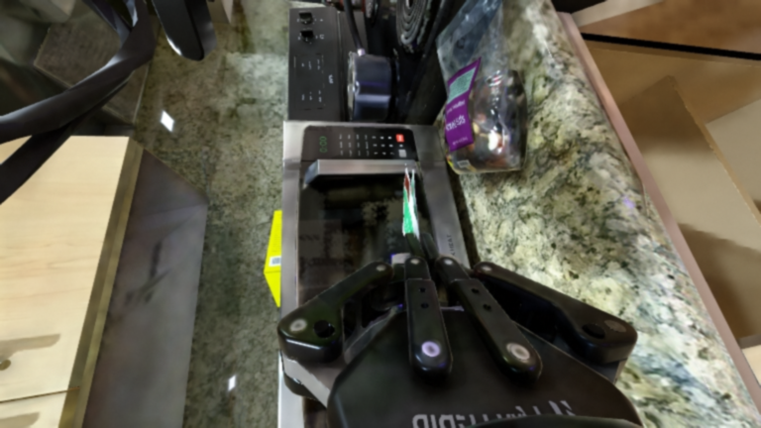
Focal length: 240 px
**Question:** offset fingertips→the spot at pixel [386, 247], gripper frame, all three axes
**Answer:** Estimate: 1.4 cm to the left, 7.8 cm down and 14.7 cm forward.

**Question:** offset fingertips→the spot at pixel [353, 348], gripper frame, all three axes
**Answer:** Estimate: 5.7 cm to the left, 17.0 cm down and 6.2 cm forward.

**Question:** In which lateral direction, left or right, does the spot at pixel [314, 243] sit relative to the gripper?
**Answer:** I'm going with left.

